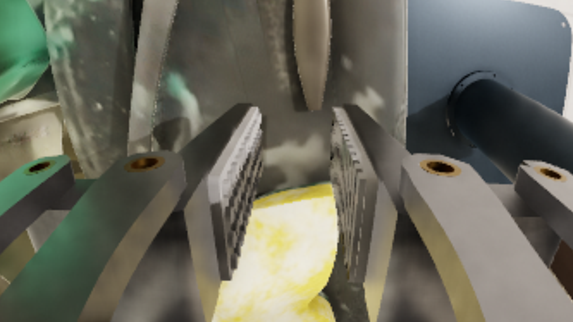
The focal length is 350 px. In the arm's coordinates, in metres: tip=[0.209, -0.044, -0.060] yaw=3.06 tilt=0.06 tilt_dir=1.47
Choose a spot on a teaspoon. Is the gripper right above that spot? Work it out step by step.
Teaspoon: at (307, 9)
Going straight down, the gripper lands at: (298, 110)
Offset right in the picture ≈ 0.003 m
Offset up in the picture ≈ 0.039 m
Picture right, in the arm's axes = (cos(yaw), sin(yaw)) = (cos(3.06), sin(3.06)) = (-0.997, 0.082)
Picture up, in the arm's axes = (-sin(yaw), cos(yaw)) = (-0.082, -0.997)
Move = offset right · picture right + offset up · picture up = 0.003 · (-0.997, 0.082) + 0.039 · (-0.082, -0.997) = (-0.006, -0.039) m
New position = tip + move = (0.209, -0.044) + (-0.006, -0.039) = (0.203, -0.083) m
Length of the move = √((-0.006)² + (-0.039)²) = 0.039 m
Lined up (within 0.02 m)? 0.039 ≥ 0.02, so no
